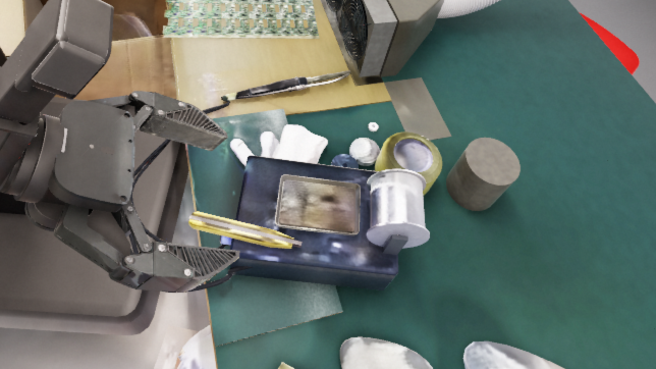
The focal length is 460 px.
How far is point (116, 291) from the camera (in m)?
1.001
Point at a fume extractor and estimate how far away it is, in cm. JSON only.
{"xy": [380, 18], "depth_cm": 71.0}
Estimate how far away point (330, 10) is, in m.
0.892
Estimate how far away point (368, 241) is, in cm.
55.0
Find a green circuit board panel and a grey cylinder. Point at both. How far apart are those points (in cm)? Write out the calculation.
Green circuit board panel: pixel (279, 1), depth ~ 88.6 cm
Grey cylinder: pixel (482, 177), depth ~ 62.3 cm
Offset in the image plane ~ 43.3 cm
Depth offset = 88.6 - 62.3 = 26.3 cm
Distance = sqrt(offset in the image plane**2 + depth offset**2) = sqrt(43.3**2 + 26.3**2) = 50.7 cm
